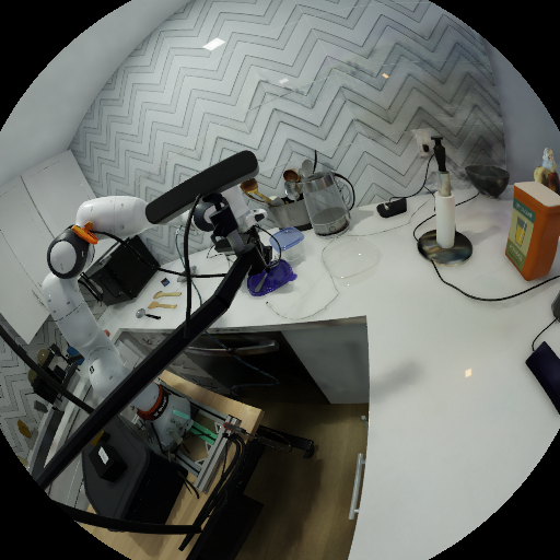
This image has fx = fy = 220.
* **pixel <130, 148> observed depth:** 915 mm.
* **the electric kettle at <324, 190> camera depth:** 715 mm.
* **which nearer the paper roll at <443, 209> or pixel <273, 280>:** The paper roll at <443, 209>.
* **estimated depth of the clear plastic container at <347, 268>:** 649 mm.
* **the orange container at <523, 256> observed depth:** 300 mm.
* **the paper towel stand at <442, 255> z distance from camera:** 496 mm.
* **front-most of pixel <237, 376>, pixel <132, 271>:** Pixel <237, 376>.
